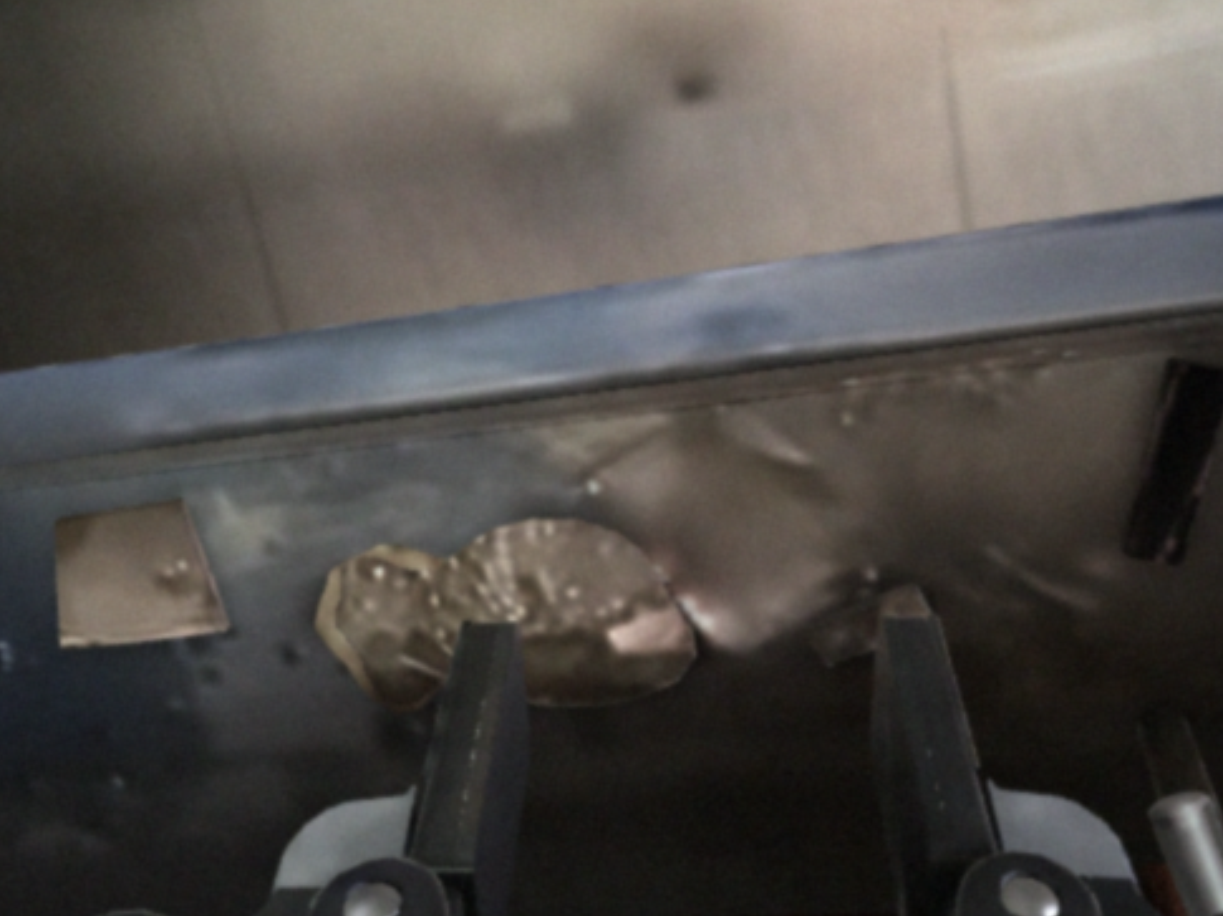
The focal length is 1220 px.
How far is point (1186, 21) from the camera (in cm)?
79.0
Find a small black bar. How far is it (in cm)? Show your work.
Pixel: (1181, 460)
Endpoints: (1150, 562), (1201, 360)
Apparent size = sqrt((1201 - 1150)**2 + (562 - 360)**2) = 208 px
Actual size ~ 6.3 cm
Depth = focal length * actual size / apparent size = 1220 * 6.3 / 208 = 37.0 cm
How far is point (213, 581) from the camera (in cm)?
42.6
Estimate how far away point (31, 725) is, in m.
0.46
